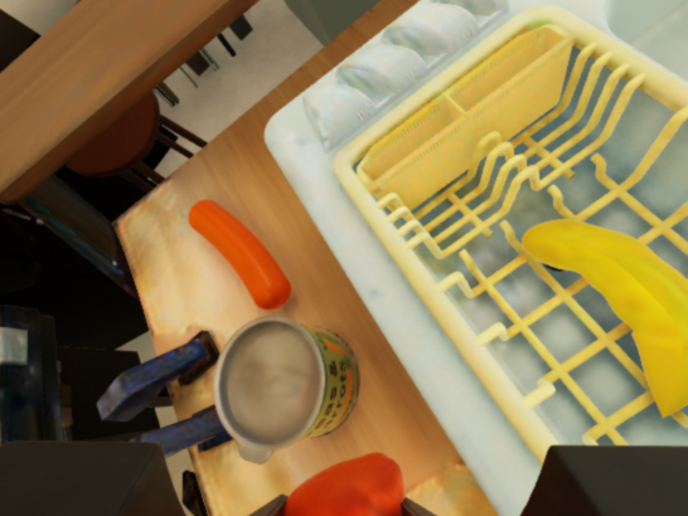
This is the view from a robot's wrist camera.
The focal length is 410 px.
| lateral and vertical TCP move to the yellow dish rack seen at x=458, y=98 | 5.7 cm right; 13.1 cm up |
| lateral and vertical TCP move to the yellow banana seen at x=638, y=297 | 11.8 cm right; 5.6 cm up |
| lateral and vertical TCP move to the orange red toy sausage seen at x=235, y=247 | 7.1 cm left; 3.3 cm up |
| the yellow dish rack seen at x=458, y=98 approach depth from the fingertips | 10.1 cm |
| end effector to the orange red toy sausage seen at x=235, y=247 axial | 16.1 cm |
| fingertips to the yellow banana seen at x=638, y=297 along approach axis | 4.3 cm |
